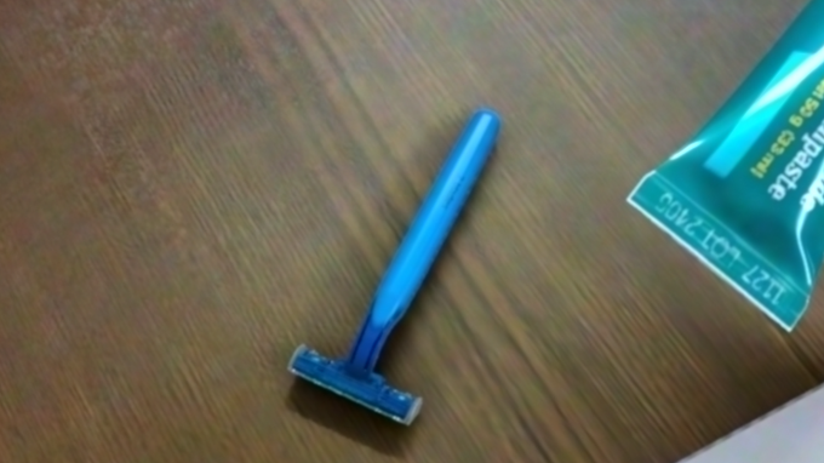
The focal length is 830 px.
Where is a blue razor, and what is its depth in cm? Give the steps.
Position in the image: (469, 148)
Endpoints: (347, 396), (479, 110)
Apparent size = √((479 - 347)² + (396 - 110)²) = 315 px
True size ≈ 11.0 cm
Depth = focal length · true size / apparent size = 830 · 11.0 / 315 = 29.0 cm
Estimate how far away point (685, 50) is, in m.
0.31
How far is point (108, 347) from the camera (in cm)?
28.0
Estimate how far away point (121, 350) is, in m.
0.28
